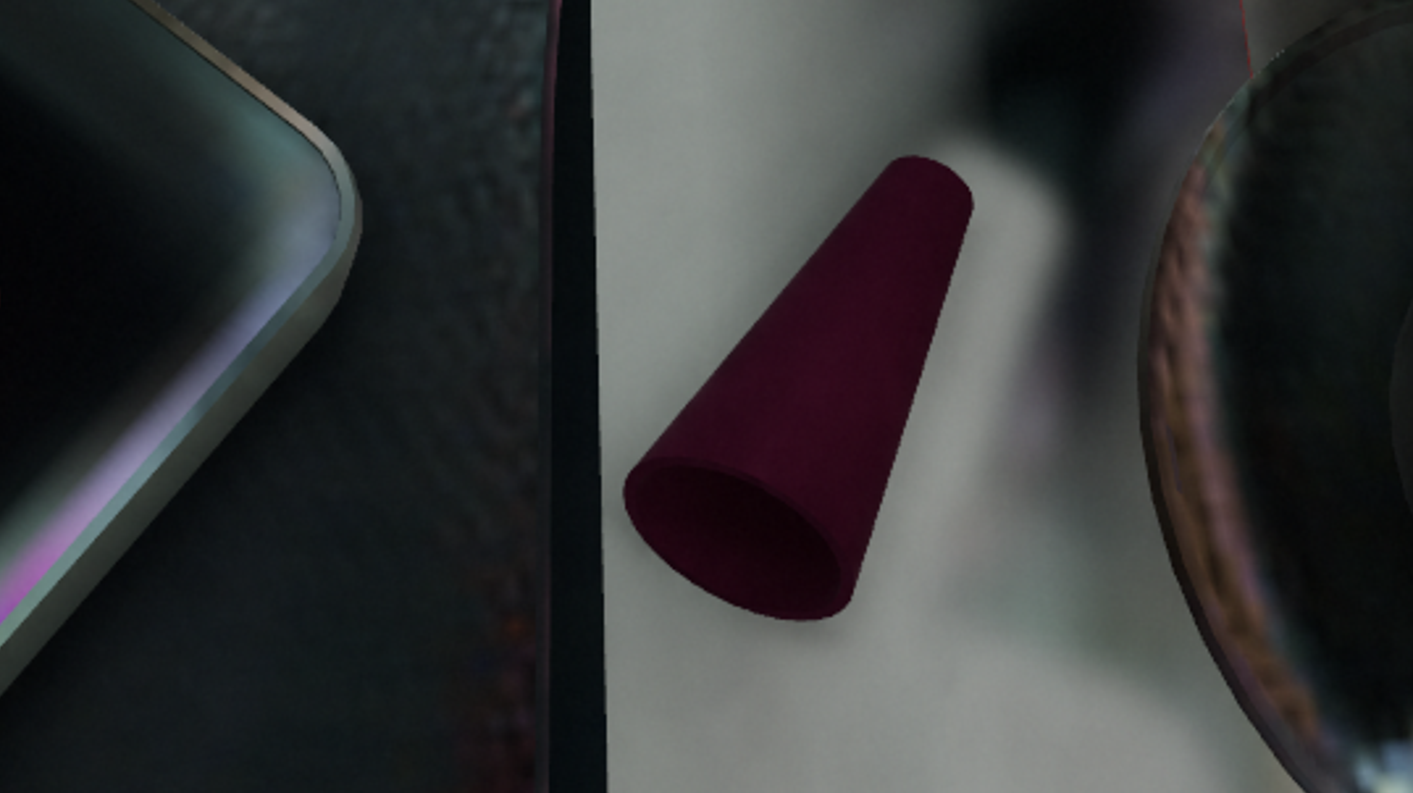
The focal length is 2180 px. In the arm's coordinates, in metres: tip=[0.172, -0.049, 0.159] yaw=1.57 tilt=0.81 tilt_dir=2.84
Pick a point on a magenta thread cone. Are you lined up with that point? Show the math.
Magenta thread cone: pixel (802, 487)
Where the gripper would land if lowered straight down: (513, 427)
Offset right in the image: about 0.093 m
Offset up in the image: about 0.058 m, after correcting for the viewing angle (in raw pixels, the point is below the landing spot)
Image right, in the arm's axes = (cos(yaw), sin(yaw)) = (cos(1.57), sin(1.57)) = (0.001, 1.000)
Image up, in the arm's axes = (-sin(yaw), cos(yaw)) = (-1.000, 0.001)
Move = offset right * image right + offset up * image up = 0.093 * (0.001, 1.000) + 0.058 * (-1.000, 0.001) = (-0.058, 0.093) m
Target = tip + move = (0.172, -0.049) + (-0.058, 0.093) = (0.114, 0.044) m
Length of the move = sqrt((-0.058)^2 + 0.093^2) = 0.110 m
Lined up (within 0.02 m)? 0.110 >= 0.02, so no
